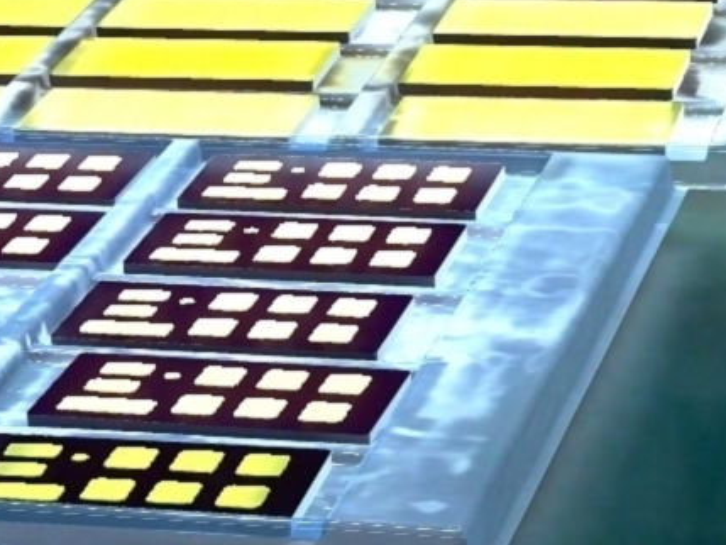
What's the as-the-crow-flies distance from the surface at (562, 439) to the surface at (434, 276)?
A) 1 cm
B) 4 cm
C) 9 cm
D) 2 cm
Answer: C) 9 cm
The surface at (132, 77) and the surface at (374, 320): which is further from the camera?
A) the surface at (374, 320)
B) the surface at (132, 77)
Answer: B) the surface at (132, 77)
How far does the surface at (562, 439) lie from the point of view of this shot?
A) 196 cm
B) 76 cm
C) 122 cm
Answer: C) 122 cm
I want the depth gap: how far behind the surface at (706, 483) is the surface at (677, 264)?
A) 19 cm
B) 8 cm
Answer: A) 19 cm
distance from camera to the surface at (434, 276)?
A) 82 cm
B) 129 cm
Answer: B) 129 cm
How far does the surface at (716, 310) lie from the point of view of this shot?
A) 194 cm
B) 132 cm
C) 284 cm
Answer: B) 132 cm
